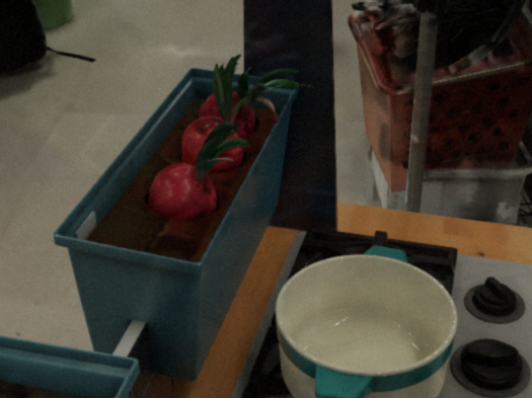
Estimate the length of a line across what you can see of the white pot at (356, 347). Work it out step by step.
Real size ~ 11.8 cm
Edges: (279, 349), (456, 327)
Size in the image = sqrt((456 - 279)**2 + (349 - 327)**2) = 178 px
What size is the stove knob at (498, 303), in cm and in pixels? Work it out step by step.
Real size ~ 3.3 cm
Edges: (480, 285), (509, 314)
Size in the image = sqrt((509 - 480)**2 + (314 - 285)**2) = 41 px
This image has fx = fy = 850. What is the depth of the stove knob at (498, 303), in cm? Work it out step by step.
Depth = focal length * real size / size in the image = 850 * 3.3 / 41 = 68.4 cm
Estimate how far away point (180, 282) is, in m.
0.539
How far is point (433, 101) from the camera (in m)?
1.416
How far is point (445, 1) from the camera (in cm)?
121.3
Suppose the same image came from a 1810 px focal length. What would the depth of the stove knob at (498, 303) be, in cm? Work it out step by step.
Depth = focal length * real size / size in the image = 1810 * 3.3 / 41 = 145.7 cm
